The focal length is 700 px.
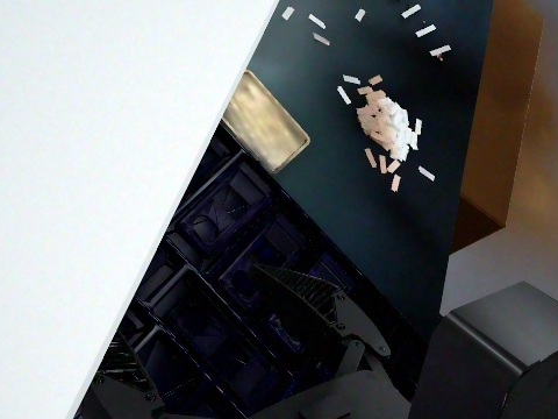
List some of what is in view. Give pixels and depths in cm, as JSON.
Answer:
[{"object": "rectangular dish", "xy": [267, 141], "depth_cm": 68.2}]

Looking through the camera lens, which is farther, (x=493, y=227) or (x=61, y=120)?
(x=493, y=227)

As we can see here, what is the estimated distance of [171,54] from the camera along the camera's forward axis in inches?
8.62

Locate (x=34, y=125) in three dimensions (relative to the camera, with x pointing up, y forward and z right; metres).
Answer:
(0.023, 0.184, -0.065)

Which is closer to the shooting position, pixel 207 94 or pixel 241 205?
pixel 207 94

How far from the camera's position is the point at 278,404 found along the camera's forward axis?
0.294 metres

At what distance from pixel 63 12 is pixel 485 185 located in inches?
40.60

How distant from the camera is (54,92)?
19.2 cm

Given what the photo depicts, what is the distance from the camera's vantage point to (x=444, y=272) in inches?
29.72

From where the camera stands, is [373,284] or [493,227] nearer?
[373,284]

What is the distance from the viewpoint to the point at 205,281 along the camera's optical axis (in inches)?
22.60

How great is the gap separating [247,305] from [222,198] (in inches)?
4.13

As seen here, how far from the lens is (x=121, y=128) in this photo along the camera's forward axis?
198mm

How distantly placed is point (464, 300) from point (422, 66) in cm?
104.9

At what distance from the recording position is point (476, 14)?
3.288 feet

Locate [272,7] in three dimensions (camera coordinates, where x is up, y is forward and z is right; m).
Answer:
(0.073, 0.253, -0.002)

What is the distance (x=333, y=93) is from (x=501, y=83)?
0.638m

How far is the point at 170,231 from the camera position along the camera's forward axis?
59.3 centimetres
